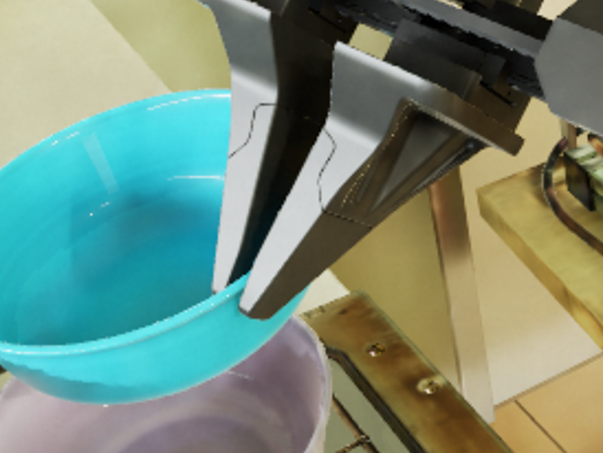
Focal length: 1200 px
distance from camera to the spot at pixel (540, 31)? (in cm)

26.9 cm.

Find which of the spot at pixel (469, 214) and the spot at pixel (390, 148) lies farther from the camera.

The spot at pixel (469, 214).

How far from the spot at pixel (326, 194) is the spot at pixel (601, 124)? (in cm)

7.3 cm.

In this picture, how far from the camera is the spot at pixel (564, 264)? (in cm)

93.6 cm.

